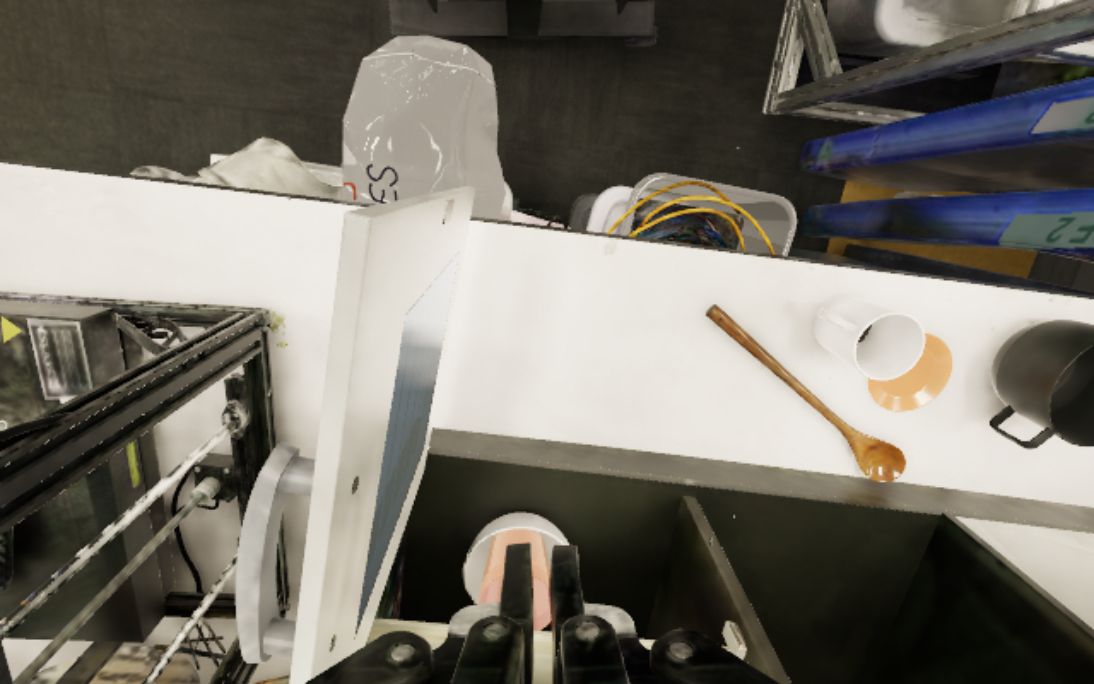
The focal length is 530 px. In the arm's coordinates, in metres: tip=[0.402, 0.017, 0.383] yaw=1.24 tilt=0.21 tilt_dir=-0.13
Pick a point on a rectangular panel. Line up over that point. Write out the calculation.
Rectangular panel: pixel (411, 276)
Where the gripper would land: (528, 279)
Gap right in the picture ≈ -0.052 m
Gap up in the picture ≈ 0.070 m
Picture right, in the arm's axes = (cos(yaw), sin(yaw)) = (cos(1.24), sin(1.24)) = (0.325, 0.946)
Picture up, in the arm's axes = (-sin(yaw), cos(yaw)) = (-0.946, 0.325)
Move = gap right * picture right + gap up * picture up = -0.052 * (0.325, 0.946) + 0.070 * (-0.946, 0.325) = (-0.083, -0.026) m
Goal = tip + move = (0.402, 0.017) + (-0.083, -0.026) = (0.319, -0.009) m
Length of the move = sqrt((-0.083)^2 + (-0.026)^2) = 0.087 m
Lined up before moving (within 0.02 m)? 0.087 >= 0.02, so no
